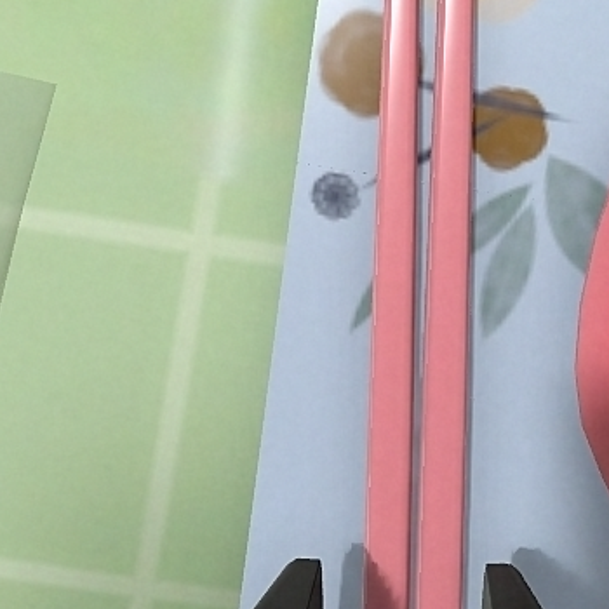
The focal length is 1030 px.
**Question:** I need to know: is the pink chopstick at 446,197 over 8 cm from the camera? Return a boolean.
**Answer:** true

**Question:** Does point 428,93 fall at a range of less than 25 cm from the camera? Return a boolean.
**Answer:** true

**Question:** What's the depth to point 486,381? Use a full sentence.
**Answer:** The estimated depth of point 486,381 from the camera is 12.2 cm.

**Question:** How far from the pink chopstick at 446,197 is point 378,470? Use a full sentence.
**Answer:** The straight-line distance between point 378,470 and the pink chopstick at 446,197 is 3.3 cm.

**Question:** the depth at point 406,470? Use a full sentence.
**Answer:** Point 406,470 has a depth from the camera of 12.0 cm.

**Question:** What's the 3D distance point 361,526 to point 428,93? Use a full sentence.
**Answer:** The Euclidean distance from point 361,526 to point 428,93 measures 5.3 cm.

